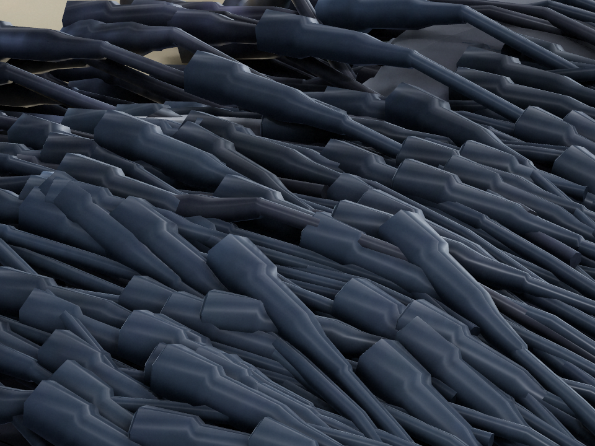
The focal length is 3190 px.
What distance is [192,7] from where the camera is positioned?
0.888 m

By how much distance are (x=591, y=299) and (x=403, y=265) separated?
0.152 feet

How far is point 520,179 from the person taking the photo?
2.537ft

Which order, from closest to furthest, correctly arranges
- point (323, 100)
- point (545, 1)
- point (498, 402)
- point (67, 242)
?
point (498, 402)
point (67, 242)
point (323, 100)
point (545, 1)

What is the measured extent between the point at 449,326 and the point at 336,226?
0.042 meters

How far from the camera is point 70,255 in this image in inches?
29.39

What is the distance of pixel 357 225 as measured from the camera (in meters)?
0.739

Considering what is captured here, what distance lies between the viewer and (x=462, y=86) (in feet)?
2.655

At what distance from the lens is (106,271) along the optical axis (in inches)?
29.24

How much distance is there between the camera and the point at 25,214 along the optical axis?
0.755m

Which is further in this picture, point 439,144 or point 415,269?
point 439,144

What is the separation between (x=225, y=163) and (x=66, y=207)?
0.045 metres

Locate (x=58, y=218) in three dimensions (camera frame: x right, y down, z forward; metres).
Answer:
(-0.056, -0.001, 0.750)

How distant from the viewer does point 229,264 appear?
726 millimetres

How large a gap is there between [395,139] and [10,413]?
0.138 meters

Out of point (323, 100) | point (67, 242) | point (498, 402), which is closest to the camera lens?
point (498, 402)

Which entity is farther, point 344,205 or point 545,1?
point 545,1

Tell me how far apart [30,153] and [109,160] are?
0.075 ft

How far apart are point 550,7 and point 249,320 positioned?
199mm

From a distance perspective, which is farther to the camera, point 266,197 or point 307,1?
point 307,1

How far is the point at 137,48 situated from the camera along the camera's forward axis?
85.3 centimetres

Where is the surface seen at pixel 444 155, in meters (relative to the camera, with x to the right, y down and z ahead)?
(0.036, -0.016, 0.778)

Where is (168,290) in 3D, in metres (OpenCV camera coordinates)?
(-0.029, 0.016, 0.728)
